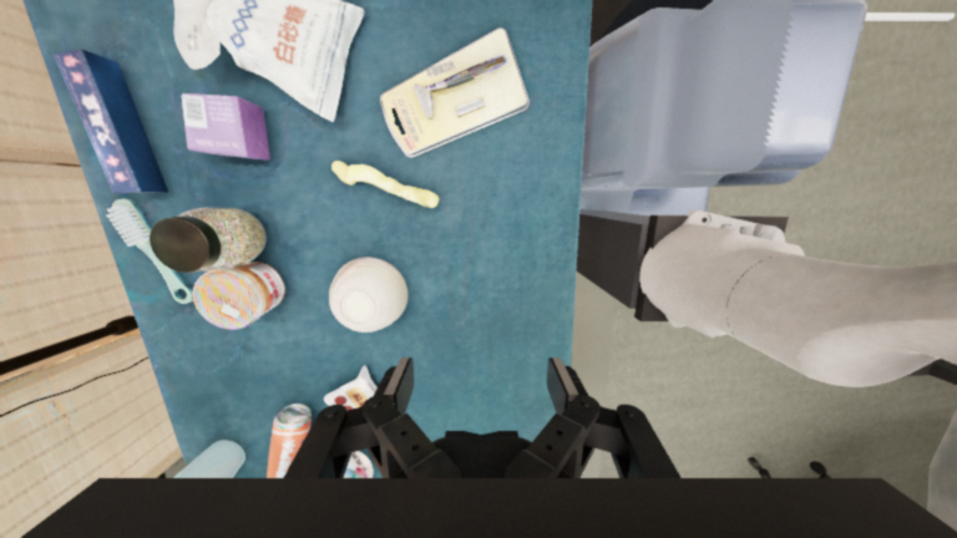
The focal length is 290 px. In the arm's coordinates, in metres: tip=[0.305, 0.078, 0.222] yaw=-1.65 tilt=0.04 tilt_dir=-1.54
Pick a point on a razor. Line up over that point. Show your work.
Razor: pixel (496, 85)
Going straight down, the gripper lands at: (472, 265)
Error right in the picture ~ 0.032 m
Error up in the picture ~ 0.249 m
Picture right, in the arm's axes = (cos(yaw), sin(yaw)) = (cos(-1.65), sin(-1.65)) = (-0.079, -0.997)
Picture up, in the arm's axes = (-sin(yaw), cos(yaw)) = (0.997, -0.079)
Move = error right * picture right + error up * picture up = 0.032 * (-0.079, -0.997) + 0.249 * (0.997, -0.079) = (0.246, -0.052) m
Goal = tip + move = (0.305, 0.078) + (0.246, -0.052) = (0.551, 0.026) m
Distance to move = sqrt(0.246**2 + (-0.052)**2) = 0.251 m
Lined up to begin with (within 0.02 m)? 0.251 >= 0.02, so no
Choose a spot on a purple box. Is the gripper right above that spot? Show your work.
Purple box: pixel (244, 121)
Going straight down, the gripper lands at: (472, 265)
Error right in the picture ~ -0.281 m
Error up in the picture ~ 0.196 m
Picture right, in the arm's axes = (cos(yaw), sin(yaw)) = (cos(-1.65), sin(-1.65)) = (-0.079, -0.997)
Picture up, in the arm's axes = (-sin(yaw), cos(yaw)) = (0.997, -0.079)
Move = error right * picture right + error up * picture up = -0.281 * (-0.079, -0.997) + 0.196 * (0.997, -0.079) = (0.218, 0.265) m
Goal = tip + move = (0.305, 0.078) + (0.218, 0.265) = (0.523, 0.343) m
Distance to move = sqrt(0.218**2 + 0.265**2) = 0.343 m
Lined up (within 0.02 m)? 0.343 >= 0.02, so no
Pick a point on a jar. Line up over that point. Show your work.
Jar: pixel (241, 249)
Going straight down, the gripper lands at: (472, 265)
Error right in the picture ~ -0.301 m
Error up in the picture ~ 0.039 m
Picture right, in the arm's axes = (cos(yaw), sin(yaw)) = (cos(-1.65), sin(-1.65)) = (-0.079, -0.997)
Picture up, in the arm's axes = (-sin(yaw), cos(yaw)) = (0.997, -0.079)
Move = error right * picture right + error up * picture up = -0.301 * (-0.079, -0.997) + 0.039 * (0.997, -0.079) = (0.063, 0.297) m
Goal = tip + move = (0.305, 0.078) + (0.063, 0.297) = (0.368, 0.375) m
Distance to move = sqrt(0.063**2 + 0.297**2) = 0.304 m
Lined up to begin with (within 0.02 m)? 0.304 >= 0.02, so no
